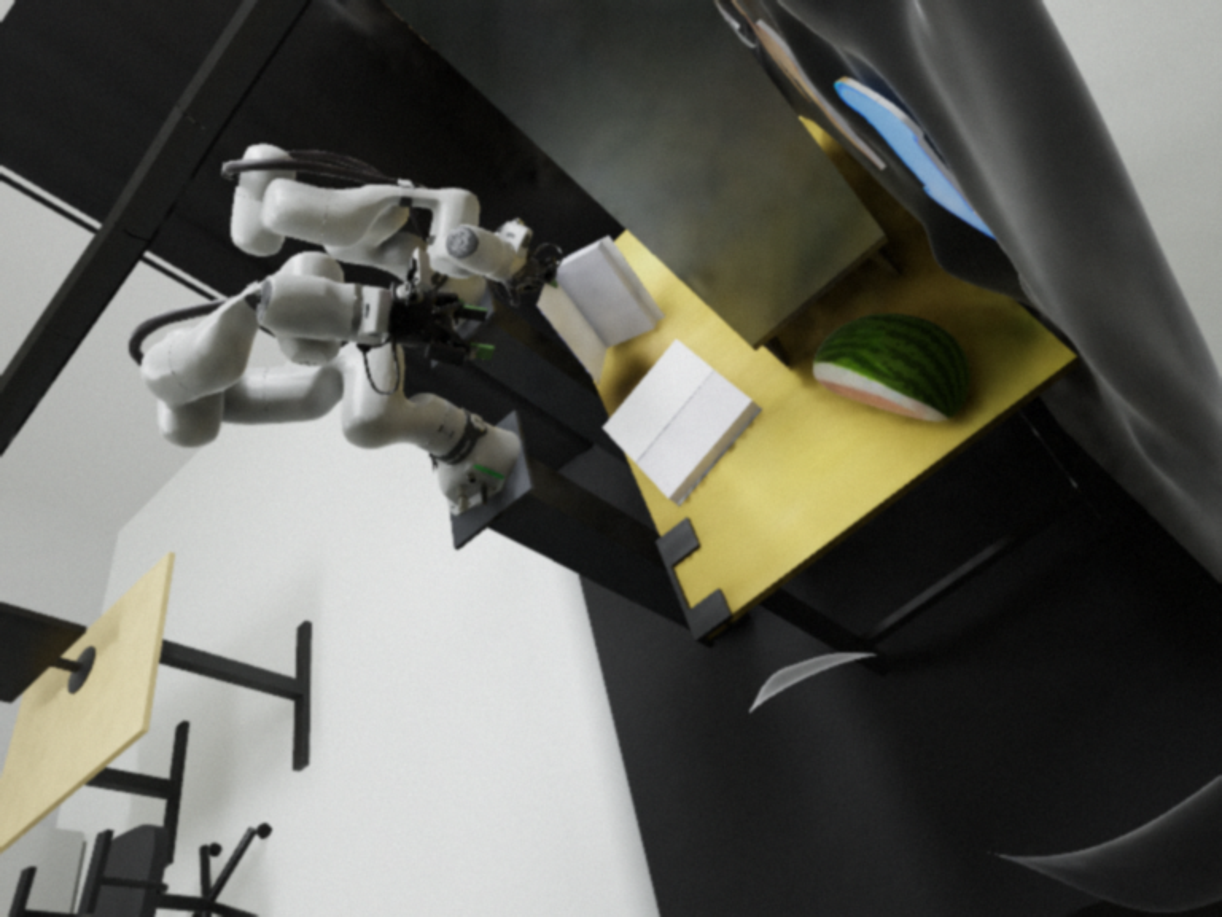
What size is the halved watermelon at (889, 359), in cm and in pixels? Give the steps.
Real size ≈ 26.6 cm
Edges: (825, 338), (968, 386)
Apparent size = √((968 - 825)² + (386 - 338)²) = 151 px
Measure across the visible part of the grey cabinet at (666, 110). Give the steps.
Real size ≈ 31.5 cm
Edges: (589, 193), (737, 35)
Apparent size = √((737 - 589)² + (193 - 35)²) = 216 px
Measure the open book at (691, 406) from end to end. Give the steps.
Real size ≈ 26.2 cm
Edges: (641, 467), (719, 374)
Apparent size = √((719 - 641)² + (467 - 374)²) = 121 px
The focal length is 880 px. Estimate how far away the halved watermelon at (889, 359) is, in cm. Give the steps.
Depth = focal length × real size / apparent size = 880 × 26.6 / 151 = 155.0 cm
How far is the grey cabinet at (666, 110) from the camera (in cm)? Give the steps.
Depth = focal length × real size / apparent size = 880 × 31.5 / 216 = 128.3 cm
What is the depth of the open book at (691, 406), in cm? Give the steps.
Depth = focal length × real size / apparent size = 880 × 26.2 / 121 = 190.5 cm
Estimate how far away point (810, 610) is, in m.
1.908
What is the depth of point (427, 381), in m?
2.894
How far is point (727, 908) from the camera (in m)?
2.172
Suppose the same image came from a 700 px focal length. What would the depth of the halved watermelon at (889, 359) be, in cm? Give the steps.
Depth = focal length × real size / apparent size = 700 × 26.6 / 151 = 123.3 cm
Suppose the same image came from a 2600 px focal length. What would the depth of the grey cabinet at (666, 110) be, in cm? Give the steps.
Depth = focal length × real size / apparent size = 2600 × 31.5 / 216 = 379.2 cm
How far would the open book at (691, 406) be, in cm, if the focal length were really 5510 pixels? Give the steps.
Depth = focal length × real size / apparent size = 5510 × 26.2 / 121 = 1193.1 cm
